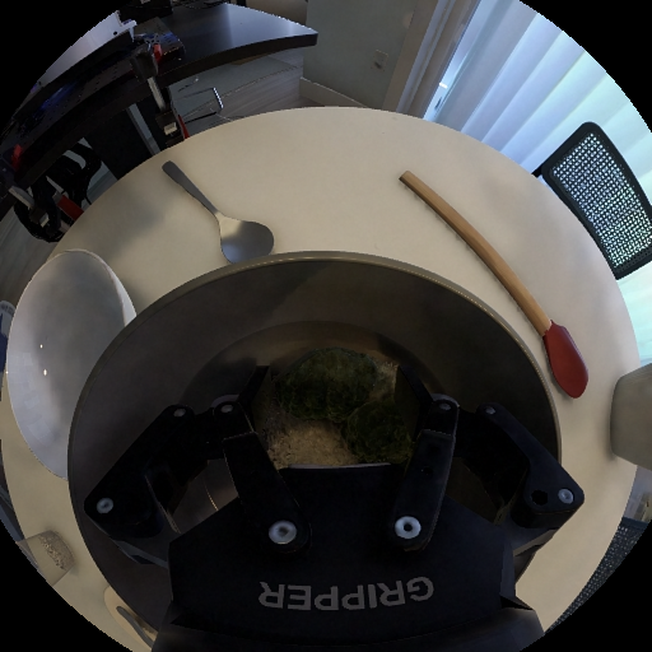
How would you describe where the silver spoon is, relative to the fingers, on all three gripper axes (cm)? 6.2 cm to the left; 7.5 cm up; 7.7 cm forward.
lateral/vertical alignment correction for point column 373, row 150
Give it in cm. 4.6 cm to the right; 17.6 cm up.
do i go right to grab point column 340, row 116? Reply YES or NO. YES.
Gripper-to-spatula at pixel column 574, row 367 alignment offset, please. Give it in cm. 26.9 cm to the right; 3.1 cm down.
